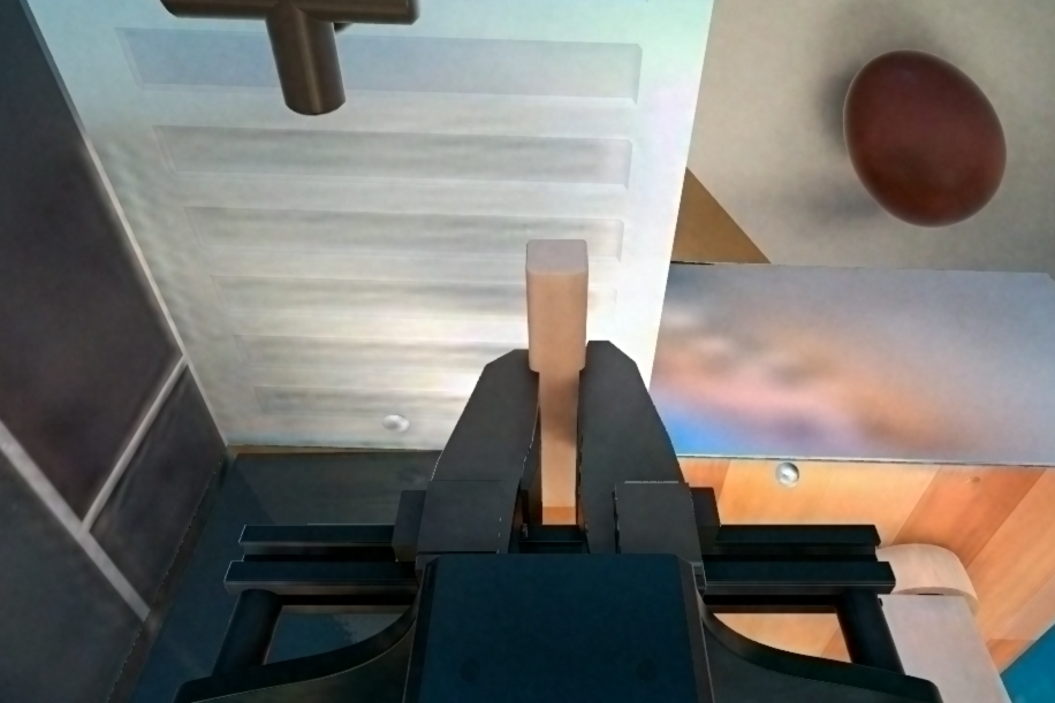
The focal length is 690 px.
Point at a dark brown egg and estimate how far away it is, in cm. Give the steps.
Position in the image: (924, 174)
Edges: (881, 54), (964, 220)
Apparent size = sqrt((964 - 881)^2 + (220 - 54)^2) = 186 px
Physical size: about 5.5 cm
Depth = focal length * physical size / apparent size = 690 * 5.5 / 186 = 20.4 cm
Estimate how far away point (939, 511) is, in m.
0.212
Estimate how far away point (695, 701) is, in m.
0.061
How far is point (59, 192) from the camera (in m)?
0.126
